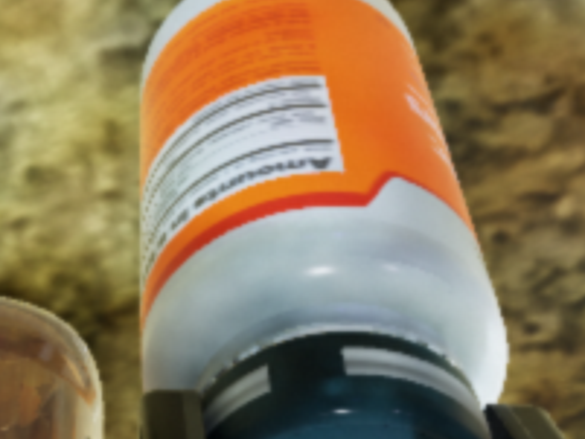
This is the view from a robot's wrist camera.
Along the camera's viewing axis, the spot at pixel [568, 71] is 26.2 cm out.
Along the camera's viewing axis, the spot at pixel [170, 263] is 17.8 cm out.
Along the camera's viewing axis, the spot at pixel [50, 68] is 24.9 cm out.
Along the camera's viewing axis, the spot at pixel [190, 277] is 17.1 cm out.
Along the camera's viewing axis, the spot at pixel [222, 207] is 17.7 cm out.
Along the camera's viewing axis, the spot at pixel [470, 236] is 18.5 cm out.
